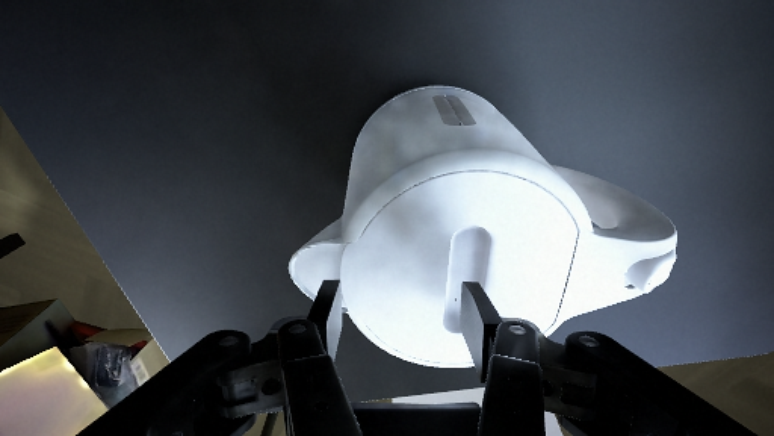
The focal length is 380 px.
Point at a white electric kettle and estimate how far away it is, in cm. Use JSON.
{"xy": [436, 155], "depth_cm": 15.3}
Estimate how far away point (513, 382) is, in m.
0.084
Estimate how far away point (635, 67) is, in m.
0.278
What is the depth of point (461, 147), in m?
0.155
